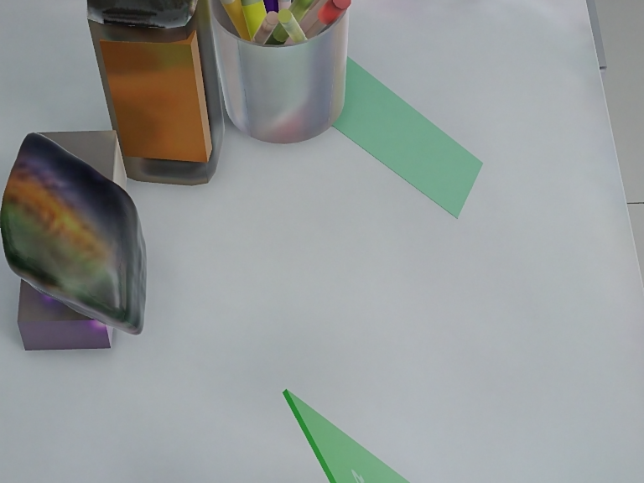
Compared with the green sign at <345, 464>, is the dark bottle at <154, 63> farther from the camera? Yes.
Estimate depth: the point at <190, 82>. 74.9 cm, roughly.
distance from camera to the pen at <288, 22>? Depth: 70.3 cm.
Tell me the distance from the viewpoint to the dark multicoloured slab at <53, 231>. Roughly 70.0 cm.
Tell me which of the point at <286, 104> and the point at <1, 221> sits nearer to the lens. Going with the point at <1, 221>.
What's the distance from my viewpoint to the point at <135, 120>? Approximately 78.2 cm.
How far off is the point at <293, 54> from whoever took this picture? I'd estimate 77.7 cm.
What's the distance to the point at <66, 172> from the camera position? It's 73.2 cm away.
